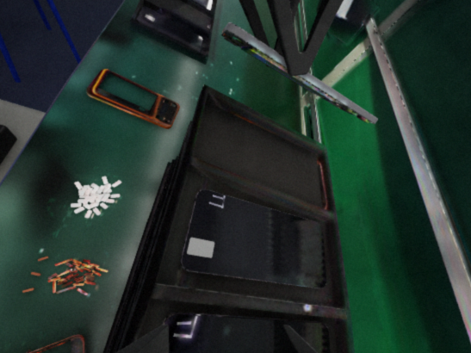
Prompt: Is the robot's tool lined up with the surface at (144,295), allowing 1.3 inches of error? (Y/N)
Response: N.

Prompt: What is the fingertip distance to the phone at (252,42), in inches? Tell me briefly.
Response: The Euclidean distance from the gripper fingertips to the phone at (252,42) is 7.0 inches.

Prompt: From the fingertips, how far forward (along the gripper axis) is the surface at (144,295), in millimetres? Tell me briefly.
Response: Along the tool axis, the surface at (144,295) sits beyond the tool tip by 45 millimetres.

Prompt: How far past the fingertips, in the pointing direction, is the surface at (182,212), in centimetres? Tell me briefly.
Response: The approach-axis offset between the TCP and the surface at (182,212) is 9.5 centimetres.

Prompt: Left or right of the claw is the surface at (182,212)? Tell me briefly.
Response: The surface at (182,212) lies to the gripper's left.

